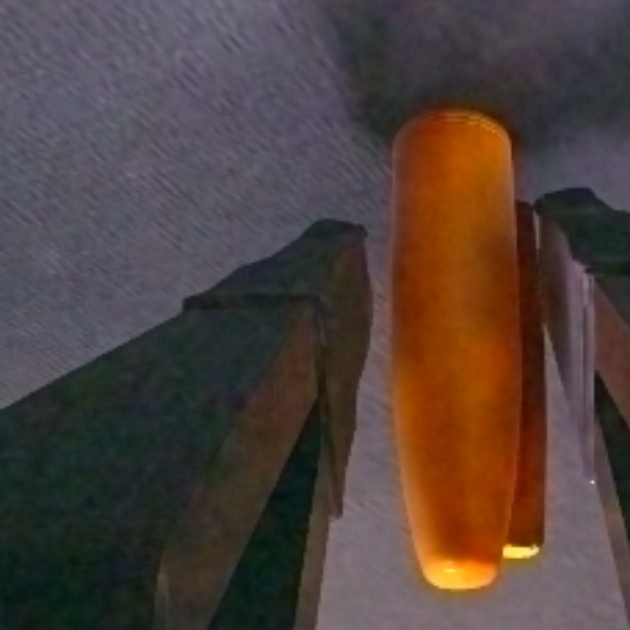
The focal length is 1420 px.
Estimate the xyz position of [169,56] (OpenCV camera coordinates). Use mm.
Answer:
(-15, -26, 147)

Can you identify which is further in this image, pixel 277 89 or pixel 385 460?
pixel 385 460

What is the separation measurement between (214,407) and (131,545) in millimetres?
21

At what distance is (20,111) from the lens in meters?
0.16

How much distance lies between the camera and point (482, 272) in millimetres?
141

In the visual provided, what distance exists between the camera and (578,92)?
0.488 feet

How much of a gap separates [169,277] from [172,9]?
49 millimetres

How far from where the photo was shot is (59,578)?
0.08 m

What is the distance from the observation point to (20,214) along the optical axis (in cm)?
17.2

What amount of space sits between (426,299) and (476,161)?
18 millimetres

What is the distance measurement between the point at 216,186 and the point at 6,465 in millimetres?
78

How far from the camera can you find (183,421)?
98mm

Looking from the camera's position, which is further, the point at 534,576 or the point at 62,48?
the point at 534,576

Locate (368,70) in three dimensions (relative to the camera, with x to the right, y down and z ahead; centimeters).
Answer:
(0.6, -2.5, 14.7)

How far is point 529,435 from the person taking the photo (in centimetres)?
14.0

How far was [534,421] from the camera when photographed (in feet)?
0.46
